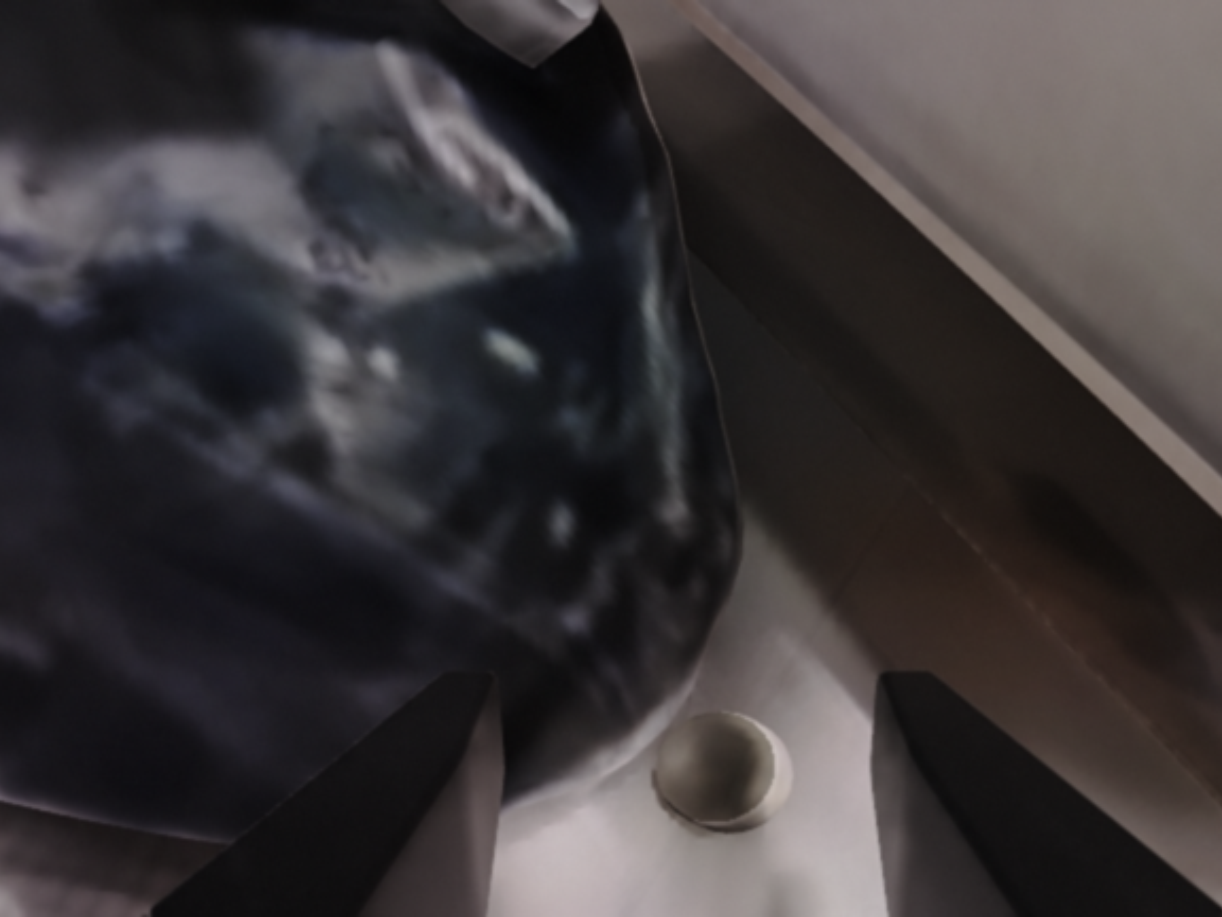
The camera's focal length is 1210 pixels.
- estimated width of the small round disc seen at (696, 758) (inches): 0.6
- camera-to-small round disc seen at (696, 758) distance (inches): 5.3
